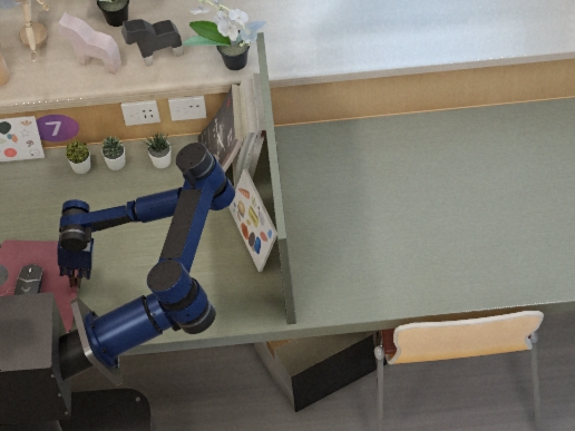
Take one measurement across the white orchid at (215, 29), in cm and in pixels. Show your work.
Real size ~ 14.6 cm
Edges: (197, 21), (249, 46)
Size in the image = sqrt((249 - 197)**2 + (46 - 21)**2) = 58 px
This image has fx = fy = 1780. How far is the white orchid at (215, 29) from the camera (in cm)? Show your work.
Distance from the camera = focal length * real size / size in the image = 1780 * 14.6 / 58 = 448.1 cm
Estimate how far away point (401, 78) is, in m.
4.477
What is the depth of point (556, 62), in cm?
448.7
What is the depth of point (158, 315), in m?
3.750
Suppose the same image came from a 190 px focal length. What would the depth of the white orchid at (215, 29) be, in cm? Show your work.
Distance from the camera = focal length * real size / size in the image = 190 * 14.6 / 58 = 47.8 cm
